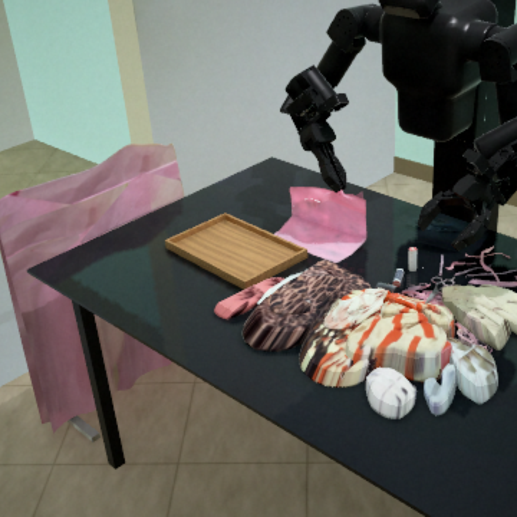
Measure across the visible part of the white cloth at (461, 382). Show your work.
Actual size ≈ 10.4 cm
Opposite edges: (442, 372), (490, 397)
Size in pixels = √((490 - 442)² + (397 - 372)²) = 54 px
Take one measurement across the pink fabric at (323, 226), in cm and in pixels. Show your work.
Actual size ≈ 17.6 cm
Opposite edges: (314, 255), (335, 192)
Size in pixels = √((335 - 314)² + (255 - 192)²) = 66 px
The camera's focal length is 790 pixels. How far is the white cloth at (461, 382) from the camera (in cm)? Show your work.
Depth = focal length · actual size / size in pixels = 790 · 10.4 / 54 = 152.1 cm
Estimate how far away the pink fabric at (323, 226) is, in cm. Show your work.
Depth = focal length · actual size / size in pixels = 790 · 17.6 / 66 = 210.7 cm
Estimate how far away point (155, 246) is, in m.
2.215
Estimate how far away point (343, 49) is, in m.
2.241
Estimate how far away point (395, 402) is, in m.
1.526
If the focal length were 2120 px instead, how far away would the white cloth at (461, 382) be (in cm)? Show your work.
Depth = focal length · actual size / size in pixels = 2120 · 10.4 / 54 = 408.3 cm
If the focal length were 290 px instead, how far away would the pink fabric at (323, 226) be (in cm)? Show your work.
Depth = focal length · actual size / size in pixels = 290 · 17.6 / 66 = 77.3 cm
